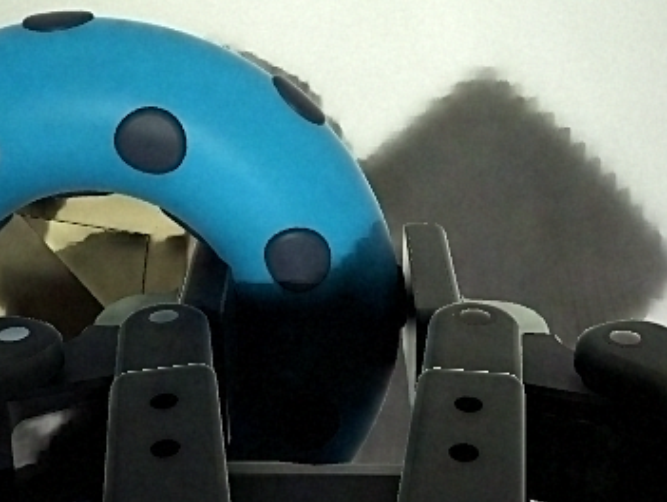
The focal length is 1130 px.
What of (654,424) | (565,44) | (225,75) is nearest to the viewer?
(654,424)

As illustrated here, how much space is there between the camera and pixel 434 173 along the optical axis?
0.30 meters

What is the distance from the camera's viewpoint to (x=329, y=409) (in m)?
0.17

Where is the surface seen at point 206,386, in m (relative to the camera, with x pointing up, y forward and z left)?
(-0.015, 0.124, 0.014)

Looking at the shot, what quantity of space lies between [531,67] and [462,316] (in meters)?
0.15

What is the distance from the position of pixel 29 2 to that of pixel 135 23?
0.13 metres

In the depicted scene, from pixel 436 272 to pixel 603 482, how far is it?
42 millimetres

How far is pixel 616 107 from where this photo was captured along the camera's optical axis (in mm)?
291

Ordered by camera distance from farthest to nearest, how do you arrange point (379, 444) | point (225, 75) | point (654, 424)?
point (379, 444) > point (225, 75) > point (654, 424)

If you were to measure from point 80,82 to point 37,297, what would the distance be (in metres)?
0.16

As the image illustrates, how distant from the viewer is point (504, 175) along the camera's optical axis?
0.978ft

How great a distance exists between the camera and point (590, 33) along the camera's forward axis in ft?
0.93

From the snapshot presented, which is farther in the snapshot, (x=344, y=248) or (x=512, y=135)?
(x=512, y=135)

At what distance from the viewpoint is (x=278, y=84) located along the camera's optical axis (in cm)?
16.8

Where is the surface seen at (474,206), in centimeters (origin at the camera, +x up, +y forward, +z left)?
(1.2, 30.1, -3.8)

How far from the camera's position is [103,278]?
250 millimetres

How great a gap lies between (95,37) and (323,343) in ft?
0.18

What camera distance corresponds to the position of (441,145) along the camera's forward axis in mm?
295

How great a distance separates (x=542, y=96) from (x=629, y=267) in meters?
0.06

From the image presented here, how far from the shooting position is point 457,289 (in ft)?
0.55

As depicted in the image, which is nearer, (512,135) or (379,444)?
(512,135)

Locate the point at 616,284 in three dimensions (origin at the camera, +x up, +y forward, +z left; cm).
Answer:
(-0.9, 31.0, -7.8)

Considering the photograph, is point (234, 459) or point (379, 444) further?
point (379, 444)
